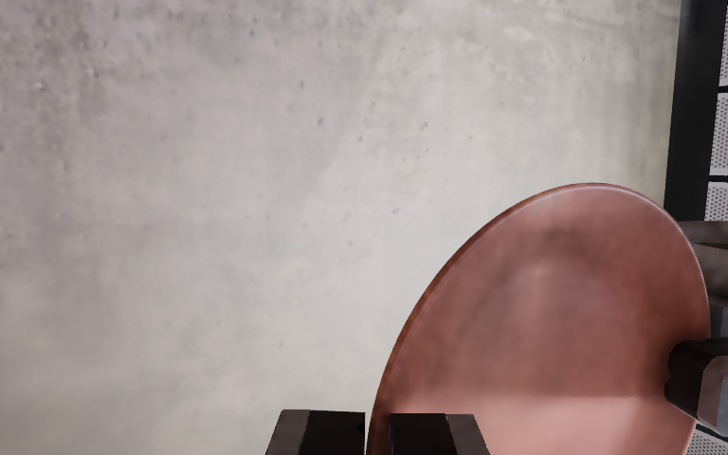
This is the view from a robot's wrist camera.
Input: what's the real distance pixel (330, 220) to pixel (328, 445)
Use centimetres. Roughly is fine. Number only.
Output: 67
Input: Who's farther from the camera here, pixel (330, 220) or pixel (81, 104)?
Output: pixel (330, 220)
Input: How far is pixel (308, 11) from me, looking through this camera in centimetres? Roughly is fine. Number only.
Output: 69
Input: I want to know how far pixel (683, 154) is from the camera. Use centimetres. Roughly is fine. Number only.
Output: 119
